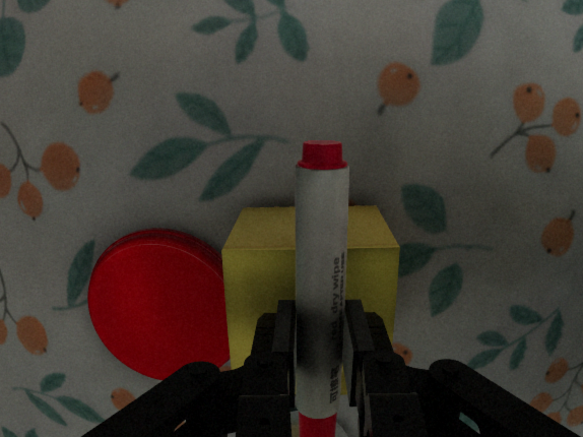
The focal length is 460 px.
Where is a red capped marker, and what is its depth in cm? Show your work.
Location: (317, 380)
Opposite edges: (295, 279), (346, 279)
Size in pixels = 346 − 295 = 51 px
Actual size ≈ 1.7 cm
Depth = focal length × actual size ÷ size in pixels = 460 × 1.7 ÷ 51 = 15.3 cm
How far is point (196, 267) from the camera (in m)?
0.24
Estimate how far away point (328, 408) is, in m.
0.16
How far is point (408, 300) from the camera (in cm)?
25.9
